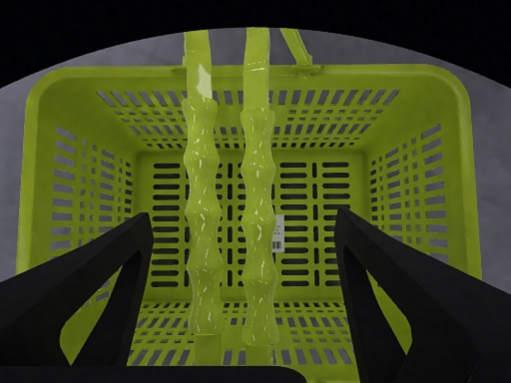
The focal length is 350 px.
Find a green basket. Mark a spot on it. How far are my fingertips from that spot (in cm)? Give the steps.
Where the fingertips would meet: at (242, 224), depth ≈ 13.3 cm
Green basket: at (419, 91), depth ≈ 29.4 cm
Forward = object depth − fingertip depth = 29.4 − 13.3 = 16.1 cm
Right of the fingertips ≈ 14.3 cm
Down from the fingertips ≈ -9.7 cm
Total distance = √(forward² + right² + down²) = √(16.1² + 14.3² + (-9.7)²) = 23.6 cm
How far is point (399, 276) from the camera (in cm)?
7.8
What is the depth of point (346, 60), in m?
0.464
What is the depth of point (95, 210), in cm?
34.8
